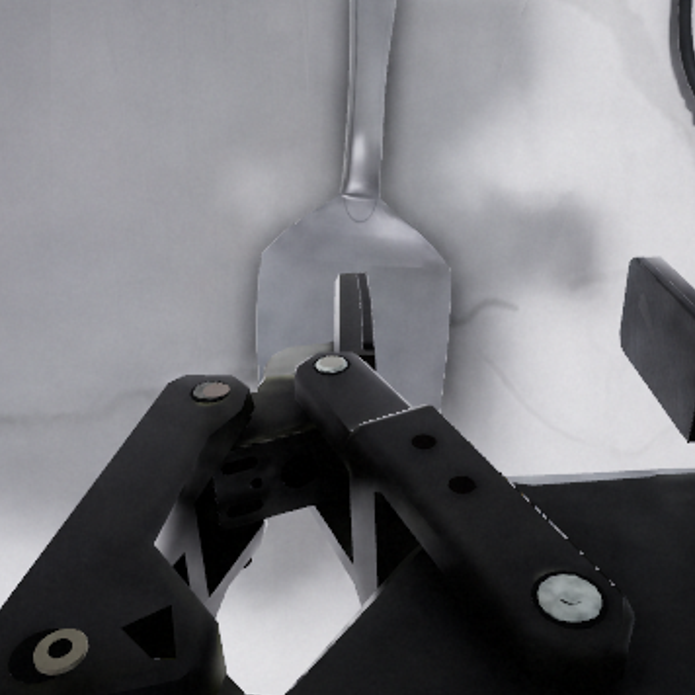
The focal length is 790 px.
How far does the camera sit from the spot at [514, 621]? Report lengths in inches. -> About 2.9 inches.
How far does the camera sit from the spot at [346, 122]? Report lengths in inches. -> About 11.1 inches.
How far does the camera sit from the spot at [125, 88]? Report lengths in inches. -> About 10.6 inches.
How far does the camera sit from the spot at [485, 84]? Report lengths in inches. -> About 11.4 inches.
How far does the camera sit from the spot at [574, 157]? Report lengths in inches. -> About 11.7 inches.
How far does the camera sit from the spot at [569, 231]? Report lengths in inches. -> About 11.8 inches.
